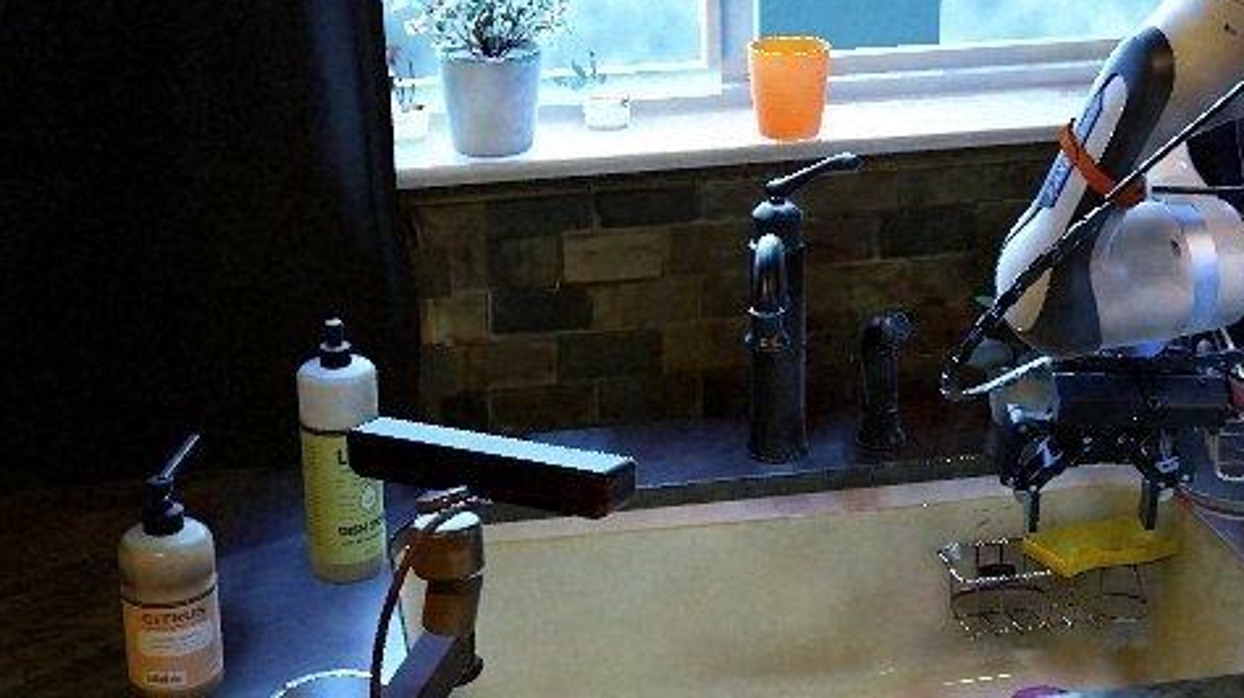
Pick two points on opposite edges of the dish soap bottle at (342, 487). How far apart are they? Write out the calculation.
True size ≈ 17.9 cm
Edges: (336, 370), (348, 585)
Size in pixels = √((348 − 336)² + (585 − 370)²) = 215 px
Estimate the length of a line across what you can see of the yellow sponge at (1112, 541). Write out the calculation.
True size ≈ 12.2 cm
Edges: (1029, 558), (1164, 532)
Size in pixels = √((1164 − 1029)² + (558 − 532)²) = 137 px
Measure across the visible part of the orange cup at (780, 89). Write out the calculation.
True size ≈ 6.8 cm
Edges: (750, 89), (826, 89)
Size in pixels = 826 − 750 = 76 px
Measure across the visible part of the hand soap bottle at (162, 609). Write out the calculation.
True size ≈ 6.5 cm
Edges: (123, 613), (217, 605)
Size in pixels = √((217 − 123)² + (613 − 605)²) = 94 px
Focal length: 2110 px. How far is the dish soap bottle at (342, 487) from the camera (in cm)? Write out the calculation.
Depth = focal length × true size / size in pixels = 2110 × 17.9 / 215 = 175.7 cm
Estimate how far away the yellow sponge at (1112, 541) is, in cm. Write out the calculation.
Depth = focal length × true size / size in pixels = 2110 × 12.2 / 137 = 187.9 cm
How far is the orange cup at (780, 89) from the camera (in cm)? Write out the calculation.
Depth = focal length × true size / size in pixels = 2110 × 6.8 / 76 = 188.8 cm
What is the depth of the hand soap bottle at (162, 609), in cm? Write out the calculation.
Depth = focal length × true size / size in pixels = 2110 × 6.5 / 94 = 145.9 cm
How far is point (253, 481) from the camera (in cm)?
187.7
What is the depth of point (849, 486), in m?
1.883
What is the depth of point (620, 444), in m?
1.940
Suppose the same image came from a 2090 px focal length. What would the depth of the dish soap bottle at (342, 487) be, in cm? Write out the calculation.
Depth = focal length × true size / size in pixels = 2090 × 17.9 / 215 = 174.0 cm
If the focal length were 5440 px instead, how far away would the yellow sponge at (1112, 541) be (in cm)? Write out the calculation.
Depth = focal length × true size / size in pixels = 5440 × 12.2 / 137 = 484.4 cm
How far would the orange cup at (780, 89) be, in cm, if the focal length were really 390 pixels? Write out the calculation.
Depth = focal length × true size / size in pixels = 390 × 6.8 / 76 = 34.9 cm
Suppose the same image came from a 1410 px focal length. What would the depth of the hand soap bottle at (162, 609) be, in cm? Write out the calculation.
Depth = focal length × true size / size in pixels = 1410 × 6.5 / 94 = 97.5 cm
